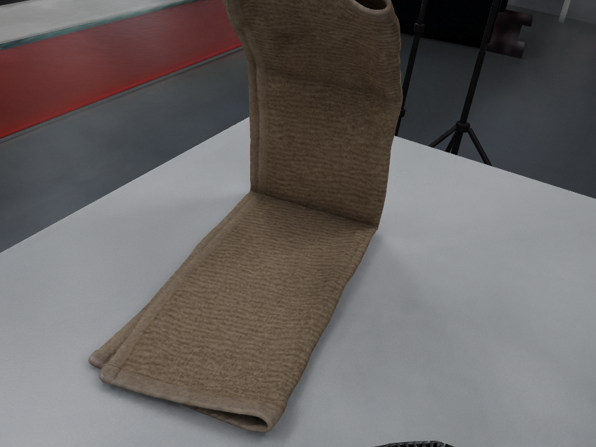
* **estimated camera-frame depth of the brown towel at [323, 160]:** 86 cm
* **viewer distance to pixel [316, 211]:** 92 cm
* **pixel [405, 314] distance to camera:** 77 cm
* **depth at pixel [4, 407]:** 56 cm
